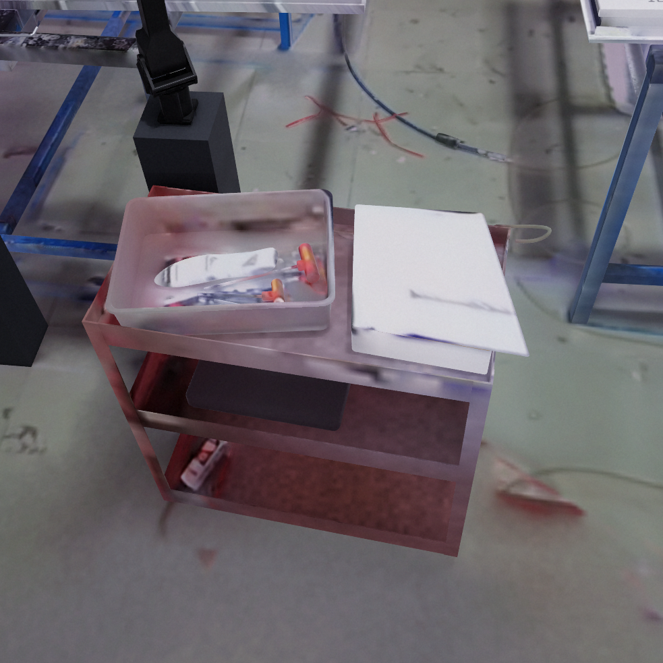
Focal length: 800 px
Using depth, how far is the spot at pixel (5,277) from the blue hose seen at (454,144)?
1.43 m
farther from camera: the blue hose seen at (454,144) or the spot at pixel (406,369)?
The blue hose seen at (454,144)
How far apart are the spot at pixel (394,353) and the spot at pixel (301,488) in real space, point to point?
0.65 m
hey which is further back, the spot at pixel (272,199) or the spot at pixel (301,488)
The spot at pixel (301,488)
